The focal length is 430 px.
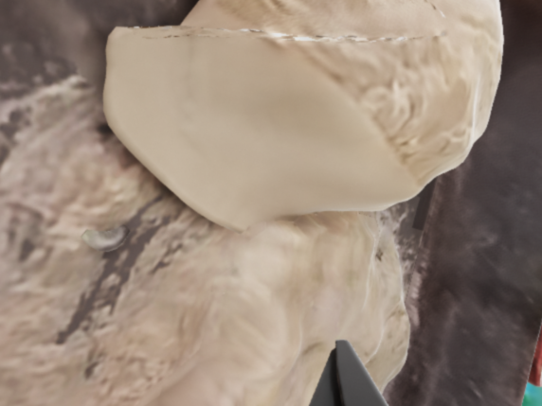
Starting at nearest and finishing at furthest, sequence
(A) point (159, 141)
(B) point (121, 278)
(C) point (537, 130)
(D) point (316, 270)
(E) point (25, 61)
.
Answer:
(E) point (25, 61)
(A) point (159, 141)
(B) point (121, 278)
(D) point (316, 270)
(C) point (537, 130)

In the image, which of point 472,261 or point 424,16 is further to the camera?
point 472,261

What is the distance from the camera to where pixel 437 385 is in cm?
43.0

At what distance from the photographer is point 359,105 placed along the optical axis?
0.623 ft

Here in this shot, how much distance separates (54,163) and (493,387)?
409mm

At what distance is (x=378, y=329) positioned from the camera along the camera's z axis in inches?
13.34

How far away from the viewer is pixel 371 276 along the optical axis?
0.339 metres

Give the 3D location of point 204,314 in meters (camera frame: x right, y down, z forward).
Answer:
(-0.036, 0.062, 0.247)

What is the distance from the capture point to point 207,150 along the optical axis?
0.208 m

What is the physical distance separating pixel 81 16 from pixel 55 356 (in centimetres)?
14.3

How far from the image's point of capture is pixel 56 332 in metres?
0.197

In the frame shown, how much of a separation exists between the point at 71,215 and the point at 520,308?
0.384 metres

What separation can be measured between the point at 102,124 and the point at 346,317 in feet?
0.652

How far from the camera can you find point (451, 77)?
0.207 meters

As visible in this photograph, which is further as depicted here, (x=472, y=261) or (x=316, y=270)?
(x=472, y=261)

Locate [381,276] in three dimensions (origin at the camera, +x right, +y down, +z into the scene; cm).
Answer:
(9.6, 6.4, 37.1)

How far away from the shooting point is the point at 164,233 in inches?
8.73
